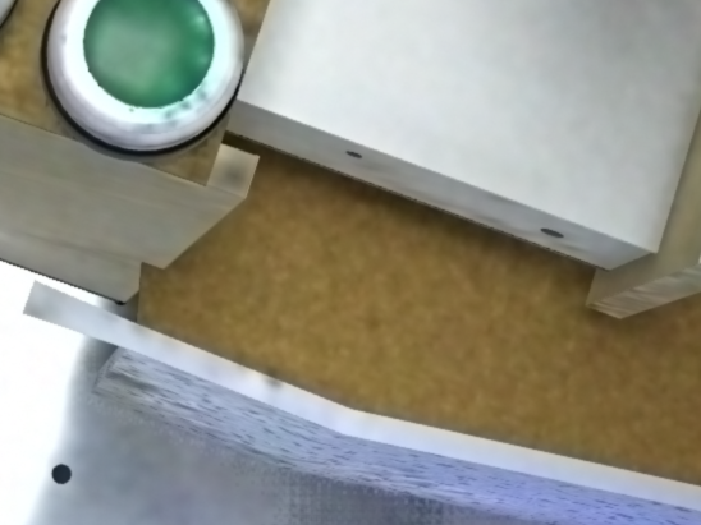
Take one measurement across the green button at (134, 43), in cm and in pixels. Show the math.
Actual size ≈ 4.3 cm
Edge pixels: (83, 43), (213, 43)
Apparent size = 213 - 83 = 130 px
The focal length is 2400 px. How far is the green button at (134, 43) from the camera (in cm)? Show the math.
Distance = focal length * actual size / apparent size = 2400 * 4.3 / 130 = 79.4 cm
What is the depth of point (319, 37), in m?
0.959
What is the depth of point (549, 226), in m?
0.973
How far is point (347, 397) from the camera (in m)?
1.053
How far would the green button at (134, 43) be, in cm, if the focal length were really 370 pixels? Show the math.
Distance = focal length * actual size / apparent size = 370 * 4.3 / 130 = 12.2 cm
